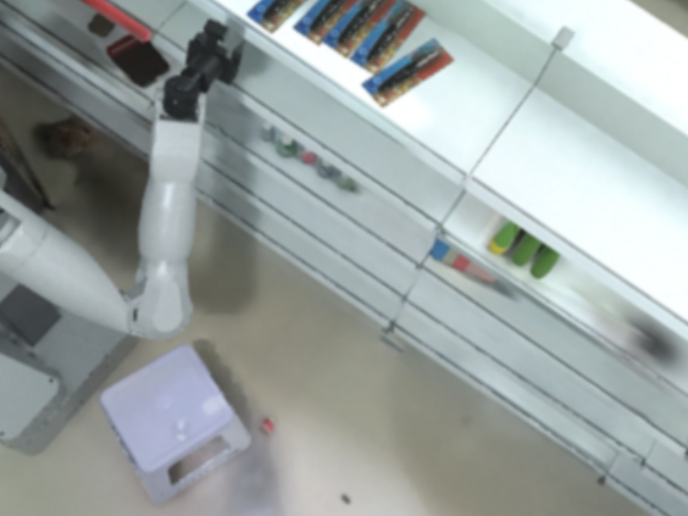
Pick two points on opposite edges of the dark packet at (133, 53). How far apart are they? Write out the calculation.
Actual span ≈ 16.3 cm
Edges: (120, 38), (155, 78)
Span in pixels = √((155 − 120)² + (78 − 38)²) = 53 px
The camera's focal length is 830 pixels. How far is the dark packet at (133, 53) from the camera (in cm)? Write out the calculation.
Distance from the camera = focal length × actual span ÷ span in pixels = 830 × 16.3 ÷ 53 = 255.3 cm
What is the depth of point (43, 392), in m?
2.357
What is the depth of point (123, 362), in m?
2.786
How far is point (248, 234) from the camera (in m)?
3.055
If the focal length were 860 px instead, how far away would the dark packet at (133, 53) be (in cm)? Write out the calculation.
Distance from the camera = focal length × actual span ÷ span in pixels = 860 × 16.3 ÷ 53 = 264.5 cm
